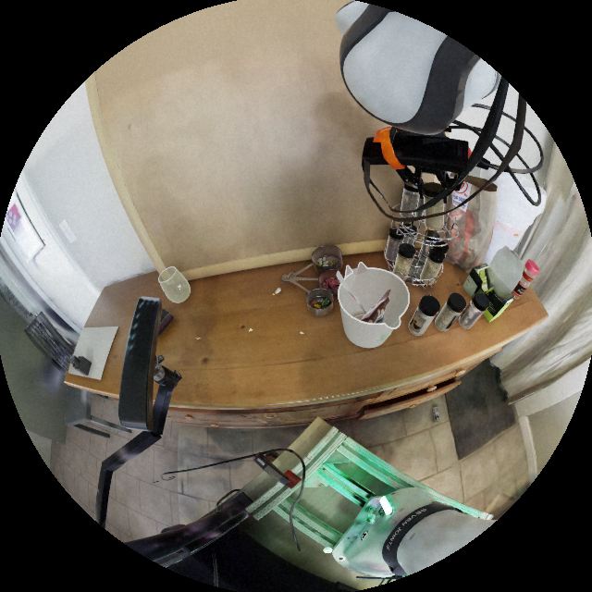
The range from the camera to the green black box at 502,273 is 350 mm.
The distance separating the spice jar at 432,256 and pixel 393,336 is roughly 211 mm.
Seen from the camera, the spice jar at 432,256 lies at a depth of 411 mm.
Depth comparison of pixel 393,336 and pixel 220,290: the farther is pixel 220,290.
